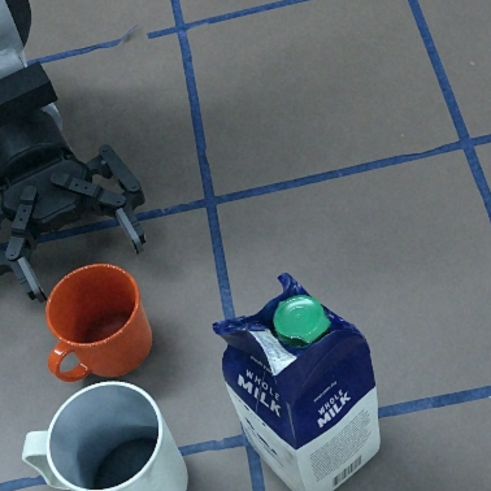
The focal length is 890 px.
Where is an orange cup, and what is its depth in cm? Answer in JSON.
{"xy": [121, 331], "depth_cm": 69.0}
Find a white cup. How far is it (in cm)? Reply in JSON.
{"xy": [122, 424], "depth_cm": 68.2}
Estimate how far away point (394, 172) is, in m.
0.811
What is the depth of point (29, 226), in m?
0.783
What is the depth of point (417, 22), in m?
0.903
